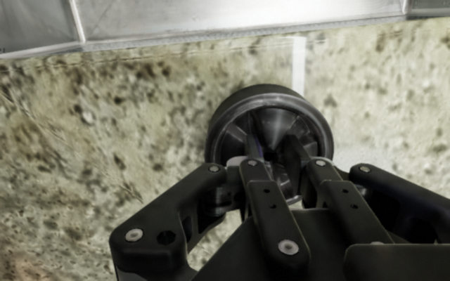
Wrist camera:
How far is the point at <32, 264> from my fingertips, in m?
The fingertips are 0.250 m from the point at <32, 264>.
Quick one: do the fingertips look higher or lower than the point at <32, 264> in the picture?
The fingertips are higher in the picture.
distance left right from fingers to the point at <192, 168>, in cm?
From here, 5.4 cm left.
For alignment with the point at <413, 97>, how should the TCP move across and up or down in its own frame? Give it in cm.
To line the gripper up with the point at <413, 97> in its own frame, it should move 10.6 cm right and 2.6 cm up.
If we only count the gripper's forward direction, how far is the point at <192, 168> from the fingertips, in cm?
2.9 cm in the pointing direction.
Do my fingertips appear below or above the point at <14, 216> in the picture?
In the picture, the fingertips are above the point at <14, 216>.
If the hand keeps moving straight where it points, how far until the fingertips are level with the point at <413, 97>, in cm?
I'd say 2.8 cm.
